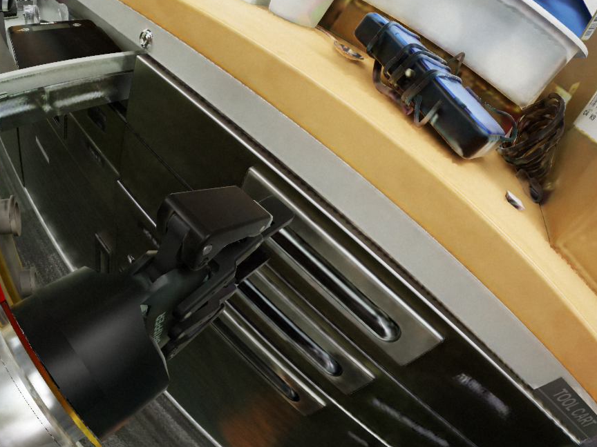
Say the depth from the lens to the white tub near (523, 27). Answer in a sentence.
It's about 0.239 m away.

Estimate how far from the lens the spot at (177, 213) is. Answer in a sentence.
Its depth is about 0.132 m.

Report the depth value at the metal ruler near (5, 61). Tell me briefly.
Roughly 0.276 m from the viewpoint.

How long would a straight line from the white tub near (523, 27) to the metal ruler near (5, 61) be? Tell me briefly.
Just about 0.560 m.

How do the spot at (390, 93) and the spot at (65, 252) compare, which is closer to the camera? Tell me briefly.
Should be the spot at (390, 93).

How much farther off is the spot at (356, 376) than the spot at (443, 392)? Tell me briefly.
Just about 0.046 m.

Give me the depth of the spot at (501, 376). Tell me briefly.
0.220 m or so.

